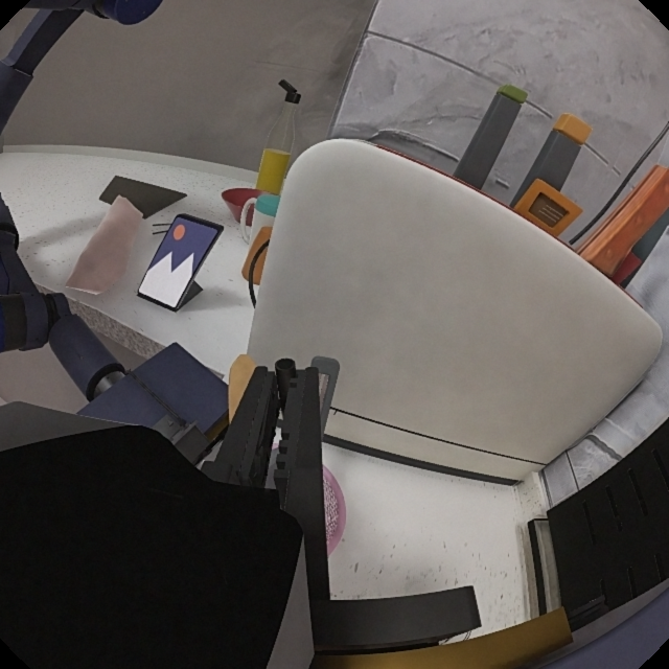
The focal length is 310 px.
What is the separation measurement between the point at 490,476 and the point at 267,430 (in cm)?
34.6

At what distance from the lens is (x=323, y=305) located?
21.1cm

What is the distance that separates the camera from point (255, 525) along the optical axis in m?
0.019

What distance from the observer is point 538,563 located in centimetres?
20.0

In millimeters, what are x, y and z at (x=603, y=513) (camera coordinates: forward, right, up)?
(161, 228, -152)

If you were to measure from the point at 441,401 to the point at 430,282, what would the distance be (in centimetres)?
11.2

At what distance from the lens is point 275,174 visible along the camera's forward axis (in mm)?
760

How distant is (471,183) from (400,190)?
7.2cm

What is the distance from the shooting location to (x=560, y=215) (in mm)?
176

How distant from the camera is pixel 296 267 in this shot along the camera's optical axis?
0.646ft

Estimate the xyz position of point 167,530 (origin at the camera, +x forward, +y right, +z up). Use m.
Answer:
(0.016, -0.011, -0.013)

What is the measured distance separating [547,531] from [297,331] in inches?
13.10

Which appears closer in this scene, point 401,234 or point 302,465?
point 302,465

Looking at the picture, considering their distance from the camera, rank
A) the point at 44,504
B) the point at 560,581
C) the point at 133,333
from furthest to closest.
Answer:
the point at 133,333 → the point at 560,581 → the point at 44,504

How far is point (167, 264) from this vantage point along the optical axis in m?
0.351

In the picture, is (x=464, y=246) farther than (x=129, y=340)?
No

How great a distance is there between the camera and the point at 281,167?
756 millimetres
